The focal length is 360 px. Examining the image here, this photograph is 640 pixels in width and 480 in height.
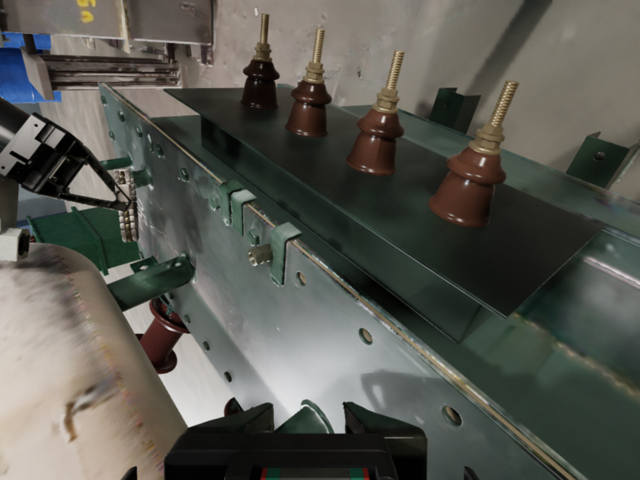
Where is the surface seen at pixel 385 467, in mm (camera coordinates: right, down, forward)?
(18, 63, 100)

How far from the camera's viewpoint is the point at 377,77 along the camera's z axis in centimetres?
113.8

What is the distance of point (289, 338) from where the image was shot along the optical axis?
1.212ft

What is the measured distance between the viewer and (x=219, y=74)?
5.897 ft

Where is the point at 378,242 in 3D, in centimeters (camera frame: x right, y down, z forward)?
(5.6, 0.2, 34.6)

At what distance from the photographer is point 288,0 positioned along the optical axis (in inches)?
52.11

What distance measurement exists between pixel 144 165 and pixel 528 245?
531mm

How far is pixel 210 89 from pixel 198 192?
0.752ft

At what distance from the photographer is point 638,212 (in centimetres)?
65.0

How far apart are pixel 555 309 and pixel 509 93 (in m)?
0.230

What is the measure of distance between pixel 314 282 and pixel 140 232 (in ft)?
1.912

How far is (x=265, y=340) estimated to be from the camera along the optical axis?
420 millimetres

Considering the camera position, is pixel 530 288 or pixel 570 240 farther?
pixel 570 240

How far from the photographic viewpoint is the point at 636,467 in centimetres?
24.5

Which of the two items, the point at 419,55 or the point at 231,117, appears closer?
the point at 231,117

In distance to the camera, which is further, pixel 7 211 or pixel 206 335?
pixel 206 335

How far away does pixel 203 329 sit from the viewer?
0.621 metres
